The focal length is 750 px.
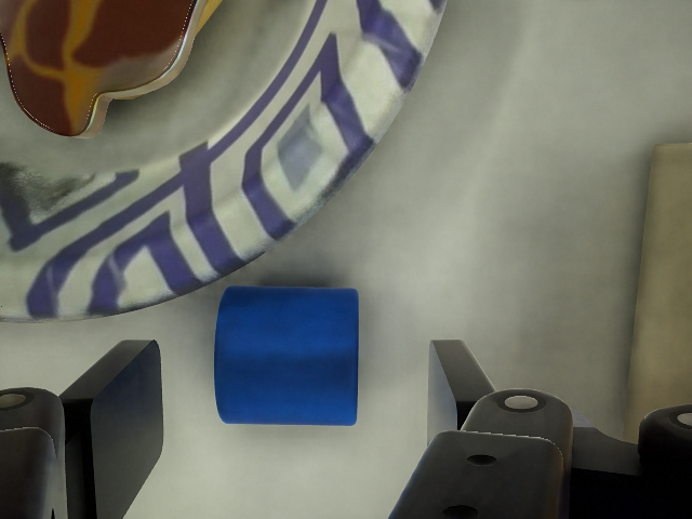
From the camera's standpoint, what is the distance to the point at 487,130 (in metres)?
0.166

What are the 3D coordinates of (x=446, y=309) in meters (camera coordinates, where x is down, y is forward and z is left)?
(0.011, 0.172, -0.023)

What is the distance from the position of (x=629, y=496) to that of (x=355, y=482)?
10.2 centimetres

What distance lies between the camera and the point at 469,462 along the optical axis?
0.204ft

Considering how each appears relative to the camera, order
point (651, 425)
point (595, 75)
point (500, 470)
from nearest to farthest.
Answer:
point (500, 470), point (651, 425), point (595, 75)

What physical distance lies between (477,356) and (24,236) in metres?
0.100

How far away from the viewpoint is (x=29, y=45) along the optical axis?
142 mm

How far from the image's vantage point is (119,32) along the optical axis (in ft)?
0.467

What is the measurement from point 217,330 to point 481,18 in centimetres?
8.7

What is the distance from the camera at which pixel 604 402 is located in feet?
0.574

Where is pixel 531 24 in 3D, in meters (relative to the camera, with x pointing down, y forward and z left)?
(-0.051, 0.163, -0.040)

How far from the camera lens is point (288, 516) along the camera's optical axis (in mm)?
179

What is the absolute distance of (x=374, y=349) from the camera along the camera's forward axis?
0.567ft

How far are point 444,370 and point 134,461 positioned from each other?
0.051 m

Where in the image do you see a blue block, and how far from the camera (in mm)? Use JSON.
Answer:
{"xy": [263, 351], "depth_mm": 144}

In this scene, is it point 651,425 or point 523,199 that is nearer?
point 651,425

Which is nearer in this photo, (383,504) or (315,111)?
(315,111)

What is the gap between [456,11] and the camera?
0.162m
